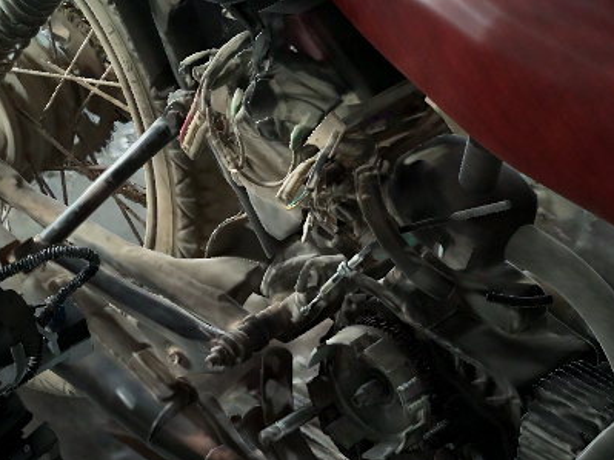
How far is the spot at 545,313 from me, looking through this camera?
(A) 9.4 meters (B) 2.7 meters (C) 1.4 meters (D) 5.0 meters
(B) 2.7 meters

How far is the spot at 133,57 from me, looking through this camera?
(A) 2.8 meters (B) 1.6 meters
(A) 2.8 meters

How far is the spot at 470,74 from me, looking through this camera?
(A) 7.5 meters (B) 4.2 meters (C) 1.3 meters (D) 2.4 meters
(D) 2.4 meters

